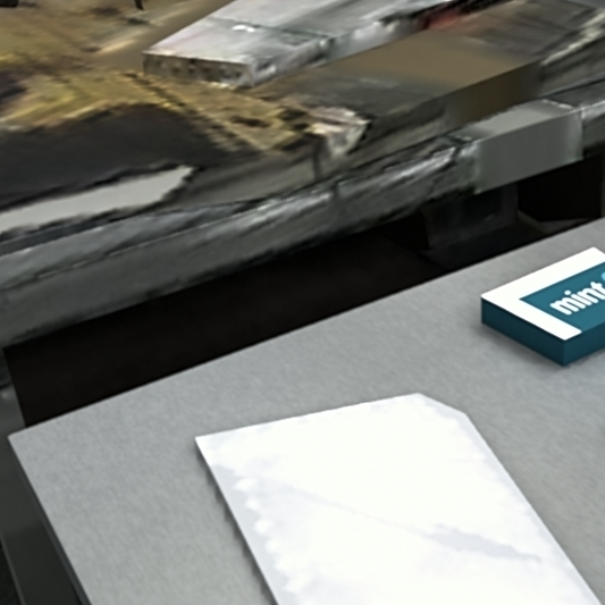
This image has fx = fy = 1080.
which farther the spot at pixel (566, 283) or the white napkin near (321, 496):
The spot at pixel (566, 283)
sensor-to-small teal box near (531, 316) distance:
65 centimeters
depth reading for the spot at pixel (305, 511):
54 centimeters
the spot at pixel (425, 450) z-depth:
58 centimeters
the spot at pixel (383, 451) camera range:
58 centimeters
